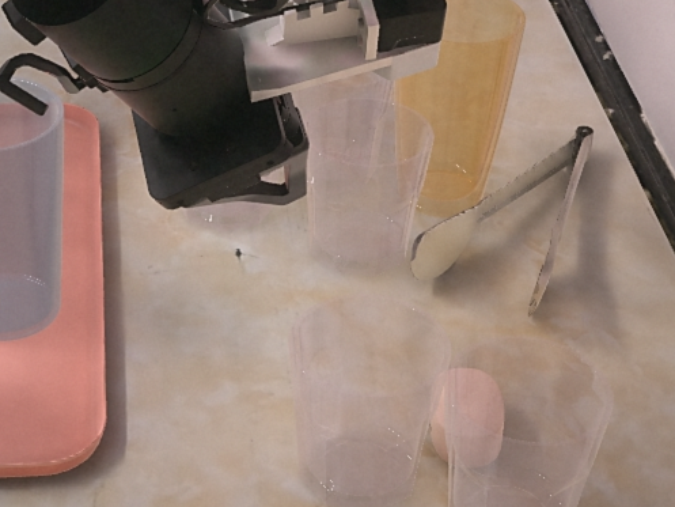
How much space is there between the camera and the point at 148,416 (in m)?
0.856

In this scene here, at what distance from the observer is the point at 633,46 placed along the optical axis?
122.6 centimetres

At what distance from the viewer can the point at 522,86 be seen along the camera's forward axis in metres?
1.185

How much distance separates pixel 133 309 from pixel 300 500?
0.626 feet

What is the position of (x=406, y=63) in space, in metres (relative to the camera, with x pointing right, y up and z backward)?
(0.031, 0.084, -0.670)

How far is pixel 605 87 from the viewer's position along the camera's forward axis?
3.993 ft

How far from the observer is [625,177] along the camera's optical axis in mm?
1087

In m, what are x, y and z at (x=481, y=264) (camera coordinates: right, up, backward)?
(0.094, -0.007, -0.991)

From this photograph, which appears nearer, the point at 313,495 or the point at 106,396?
the point at 313,495

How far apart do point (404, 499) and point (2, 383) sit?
241mm

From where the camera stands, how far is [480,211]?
99.8 centimetres

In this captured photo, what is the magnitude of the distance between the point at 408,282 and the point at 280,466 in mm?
189

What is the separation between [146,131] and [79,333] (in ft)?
0.870

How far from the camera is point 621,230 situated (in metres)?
1.032

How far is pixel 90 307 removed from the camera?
927 mm

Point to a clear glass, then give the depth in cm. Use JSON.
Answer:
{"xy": [385, 396], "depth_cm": 74.4}
